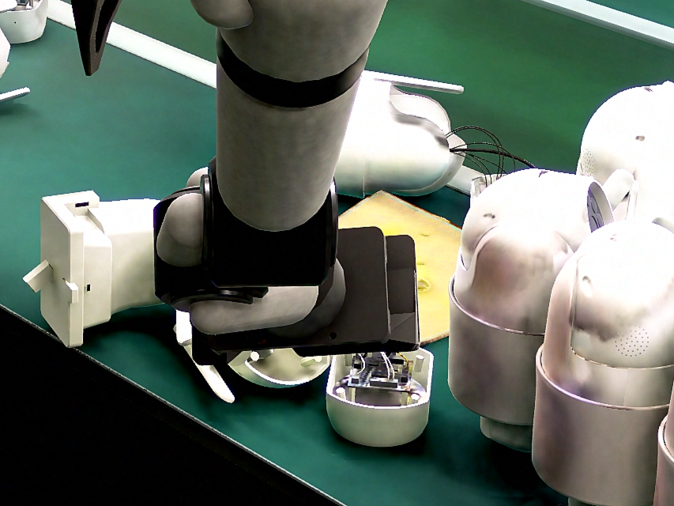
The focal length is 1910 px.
Q1. Point (295, 480) is how far from the camera?
A) 0.62 m
B) 1.21 m
C) 2.36 m
D) 0.32 m
A1. B)

Q2. Which of the two, point (423, 307) or point (250, 306), is further from the camera?
A) point (423, 307)
B) point (250, 306)
A2. A)

Q3. Distance of point (369, 188) from camera < 3.2 m?
A) No
B) Yes
A3. B)

Q4. please estimate depth for point (471, 462)
A) 2.50 m
B) 1.22 m
A4. B)

Q5. Tell me how far into the scene point (351, 322) sits, measured from the camera.
A) 0.54 m
B) 2.06 m
C) 0.28 m
D) 1.06 m
A5. D)

